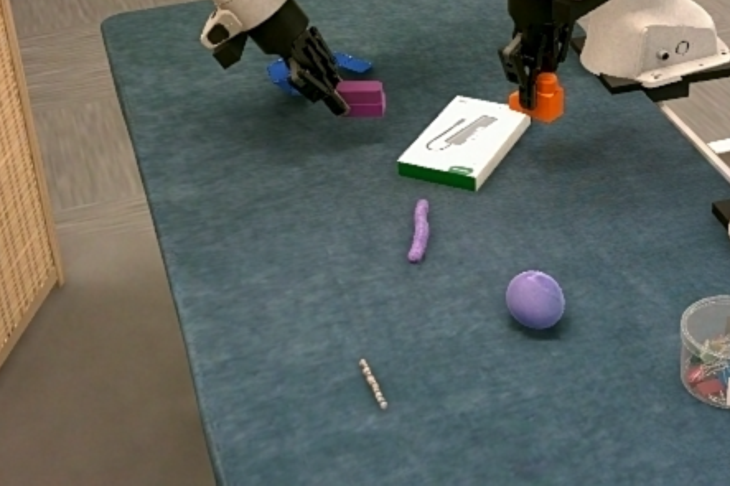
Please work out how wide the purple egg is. 0.06 meters
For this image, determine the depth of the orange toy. 1.73 meters
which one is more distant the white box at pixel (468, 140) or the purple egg The white box
